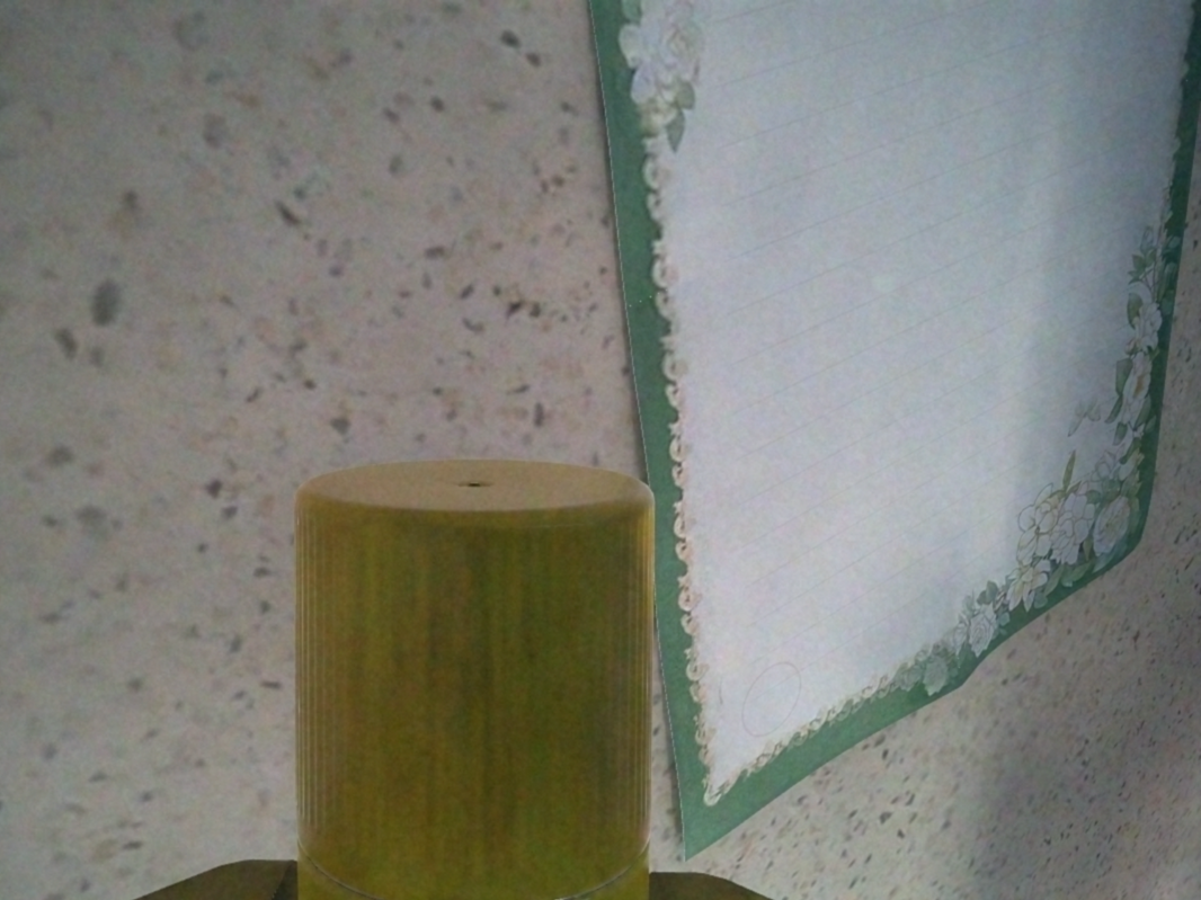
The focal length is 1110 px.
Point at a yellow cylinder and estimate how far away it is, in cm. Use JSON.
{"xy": [457, 762], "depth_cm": 6.7}
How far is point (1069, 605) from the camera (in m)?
0.299
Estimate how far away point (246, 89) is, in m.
0.136
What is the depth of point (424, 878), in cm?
6.8
